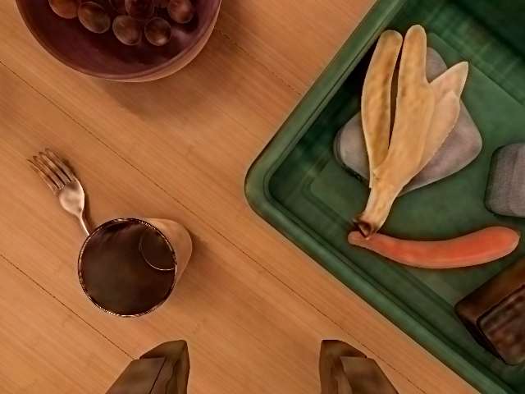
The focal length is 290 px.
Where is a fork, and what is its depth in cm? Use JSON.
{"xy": [75, 199], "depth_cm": 27.8}
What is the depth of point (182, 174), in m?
0.280
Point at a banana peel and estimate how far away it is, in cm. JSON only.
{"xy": [422, 107], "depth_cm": 22.6}
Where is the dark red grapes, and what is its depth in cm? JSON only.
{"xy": [182, 11], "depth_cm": 24.5}
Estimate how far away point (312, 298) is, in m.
0.282
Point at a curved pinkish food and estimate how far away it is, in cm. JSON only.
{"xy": [501, 236], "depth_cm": 24.8}
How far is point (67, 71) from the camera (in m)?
0.279
